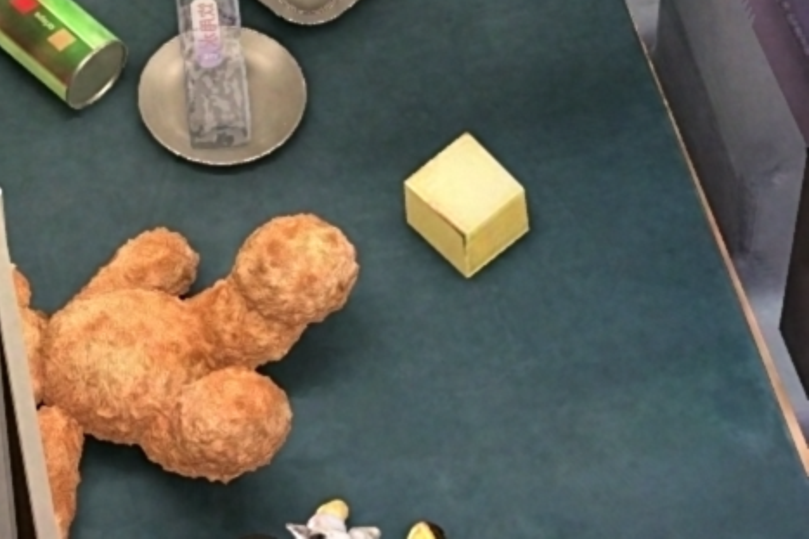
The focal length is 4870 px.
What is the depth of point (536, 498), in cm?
365.0
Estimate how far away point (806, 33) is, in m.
4.048
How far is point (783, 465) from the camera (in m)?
3.662
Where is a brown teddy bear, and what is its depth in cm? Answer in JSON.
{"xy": [194, 413], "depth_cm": 355.1}
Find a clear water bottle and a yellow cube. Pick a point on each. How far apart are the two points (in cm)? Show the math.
Clear water bottle: pixel (222, 56), depth ≈ 381.9 cm
Yellow cube: pixel (491, 203), depth ≈ 373.0 cm
Gap in the image plane ≈ 23.3 cm
Depth gap = 381.9 - 373.0 = 8.9 cm
Total distance = sqrt(gap in the image plane^2 + depth gap^2) = sqrt(23.3^2 + 8.9^2) = 24.9 cm
